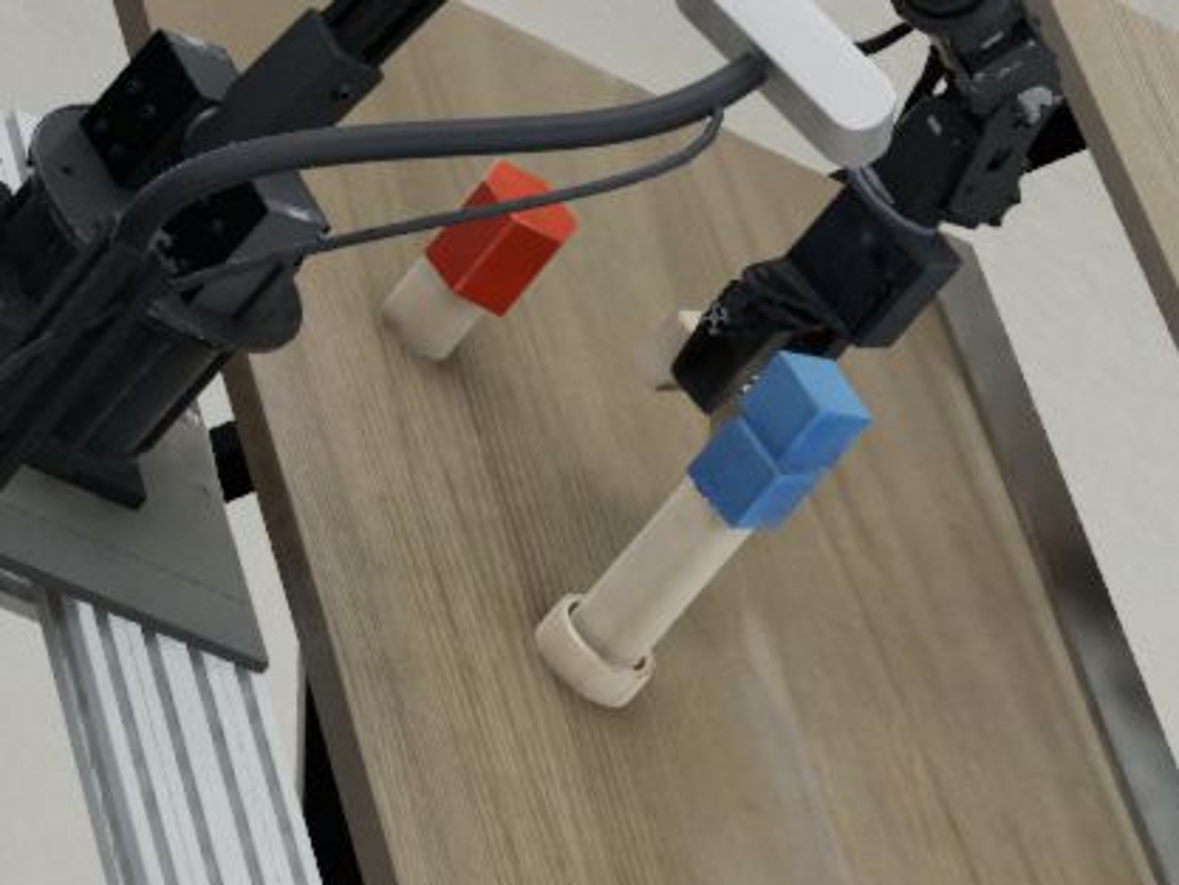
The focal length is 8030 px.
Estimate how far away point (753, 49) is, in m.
2.538
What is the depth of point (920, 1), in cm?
287.5
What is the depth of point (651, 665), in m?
2.939
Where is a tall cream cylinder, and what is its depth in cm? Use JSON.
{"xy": [657, 586], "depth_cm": 290.8}
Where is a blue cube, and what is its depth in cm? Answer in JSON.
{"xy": [804, 408], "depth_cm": 287.9}
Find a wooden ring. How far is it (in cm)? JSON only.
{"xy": [566, 648], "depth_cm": 291.6}
